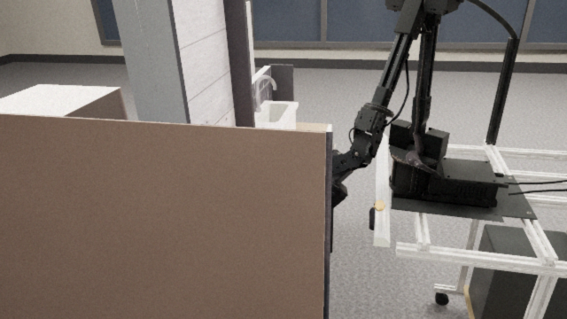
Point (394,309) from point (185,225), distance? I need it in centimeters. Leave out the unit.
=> 92.1
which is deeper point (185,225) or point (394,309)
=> point (394,309)
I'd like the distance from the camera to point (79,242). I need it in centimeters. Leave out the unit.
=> 70.9
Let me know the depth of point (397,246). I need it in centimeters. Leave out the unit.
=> 69.1
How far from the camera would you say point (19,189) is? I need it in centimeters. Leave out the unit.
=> 68.1
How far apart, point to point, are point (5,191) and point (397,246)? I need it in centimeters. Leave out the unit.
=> 70.4
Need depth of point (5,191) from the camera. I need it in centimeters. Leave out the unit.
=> 69.3
